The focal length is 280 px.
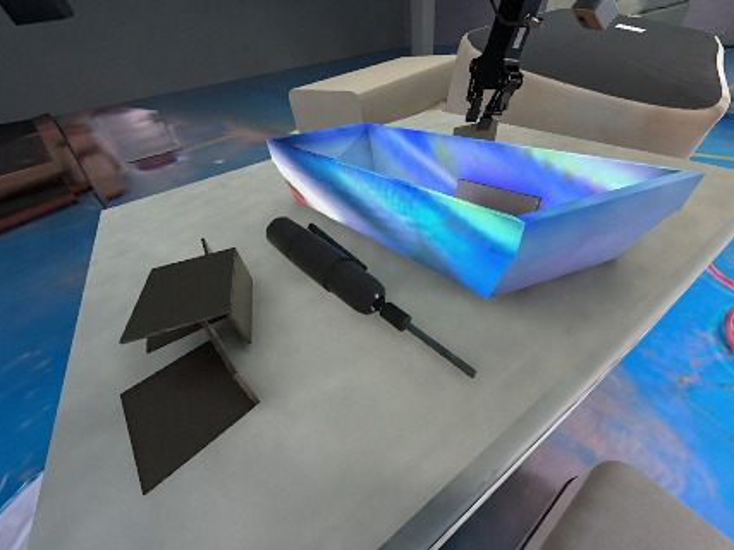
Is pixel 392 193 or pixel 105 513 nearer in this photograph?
pixel 105 513

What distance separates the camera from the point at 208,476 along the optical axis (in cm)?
15.8

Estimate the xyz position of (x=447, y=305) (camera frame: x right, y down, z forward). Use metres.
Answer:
(0.065, 0.024, 0.227)

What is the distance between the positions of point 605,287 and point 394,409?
19.3cm

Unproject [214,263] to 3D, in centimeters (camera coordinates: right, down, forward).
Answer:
(-12.7, -0.9, 23.8)

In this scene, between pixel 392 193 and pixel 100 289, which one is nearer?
pixel 392 193

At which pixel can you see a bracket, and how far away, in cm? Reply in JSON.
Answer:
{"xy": [183, 416], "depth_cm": 18.5}

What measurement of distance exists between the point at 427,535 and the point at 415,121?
2.207 feet

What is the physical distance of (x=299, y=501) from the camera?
0.145 meters

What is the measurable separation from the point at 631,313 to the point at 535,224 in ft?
0.416

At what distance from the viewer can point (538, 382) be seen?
18.0 cm

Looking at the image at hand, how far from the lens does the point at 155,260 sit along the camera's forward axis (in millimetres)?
327

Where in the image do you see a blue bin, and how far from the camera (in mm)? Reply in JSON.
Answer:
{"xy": [507, 251], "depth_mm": 183}

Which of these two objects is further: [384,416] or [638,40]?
[638,40]

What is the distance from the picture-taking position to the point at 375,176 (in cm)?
24.1

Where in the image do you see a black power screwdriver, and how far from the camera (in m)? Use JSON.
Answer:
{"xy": [337, 270], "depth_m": 0.230}

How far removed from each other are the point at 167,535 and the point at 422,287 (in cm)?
21.3

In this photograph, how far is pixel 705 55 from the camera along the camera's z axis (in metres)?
0.933

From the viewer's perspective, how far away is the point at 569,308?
21.1cm

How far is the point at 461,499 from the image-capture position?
158mm
